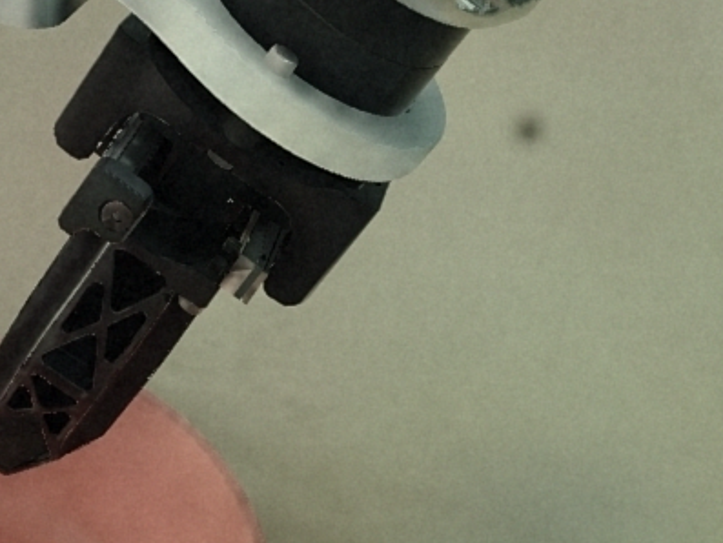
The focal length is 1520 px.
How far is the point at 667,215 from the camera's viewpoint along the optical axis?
513mm

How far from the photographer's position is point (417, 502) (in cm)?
40.7

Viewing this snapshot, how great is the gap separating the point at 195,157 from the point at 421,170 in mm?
225

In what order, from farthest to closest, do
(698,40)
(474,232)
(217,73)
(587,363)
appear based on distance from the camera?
(698,40) → (474,232) → (587,363) → (217,73)

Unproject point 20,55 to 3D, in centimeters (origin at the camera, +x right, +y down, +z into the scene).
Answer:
(-11.5, -7.3, 51.0)

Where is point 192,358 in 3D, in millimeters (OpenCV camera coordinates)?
(-48, 24, 428)

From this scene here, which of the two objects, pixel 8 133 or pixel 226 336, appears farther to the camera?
pixel 8 133

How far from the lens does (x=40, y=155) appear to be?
476mm

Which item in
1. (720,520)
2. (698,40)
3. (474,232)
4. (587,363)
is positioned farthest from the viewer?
(698,40)

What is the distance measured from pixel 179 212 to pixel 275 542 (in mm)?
95

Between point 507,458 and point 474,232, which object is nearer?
point 507,458

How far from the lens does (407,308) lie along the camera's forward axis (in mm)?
458

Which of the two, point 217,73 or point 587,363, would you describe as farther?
point 587,363

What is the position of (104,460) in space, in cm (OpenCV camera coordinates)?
(-6.0, 4.4, 35.3)

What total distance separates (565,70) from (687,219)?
0.272 ft

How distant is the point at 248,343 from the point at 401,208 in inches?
3.22

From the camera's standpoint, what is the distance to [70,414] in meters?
0.307

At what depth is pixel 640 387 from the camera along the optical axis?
45.3 cm

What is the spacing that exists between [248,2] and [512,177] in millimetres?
251

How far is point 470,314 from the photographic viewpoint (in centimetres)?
46.2

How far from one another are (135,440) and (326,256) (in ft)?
0.257

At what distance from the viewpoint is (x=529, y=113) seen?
540 mm

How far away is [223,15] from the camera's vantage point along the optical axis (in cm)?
27.2
